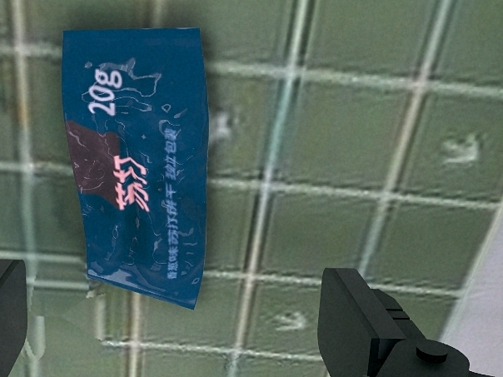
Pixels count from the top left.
How wide is the blue snack packet, so I know how far to open the claw? 5.3 centimeters
Camera distance of the blue snack packet? 21.8 centimeters
